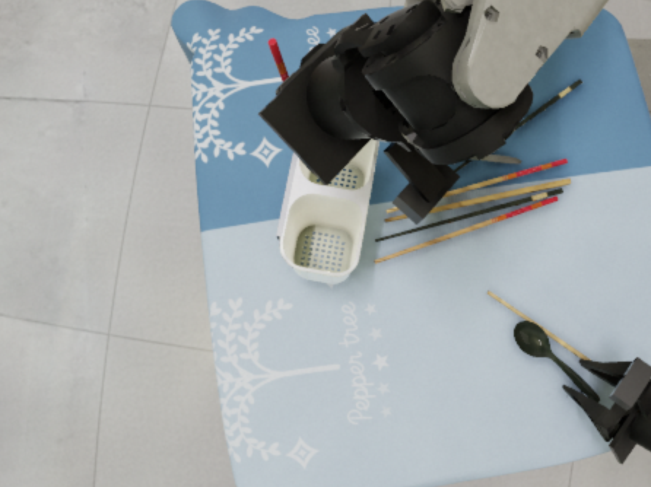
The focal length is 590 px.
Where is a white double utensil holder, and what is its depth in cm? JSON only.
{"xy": [343, 217], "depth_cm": 61.3}
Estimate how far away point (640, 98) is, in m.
0.710
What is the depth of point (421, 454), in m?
0.628
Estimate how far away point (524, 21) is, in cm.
23.1
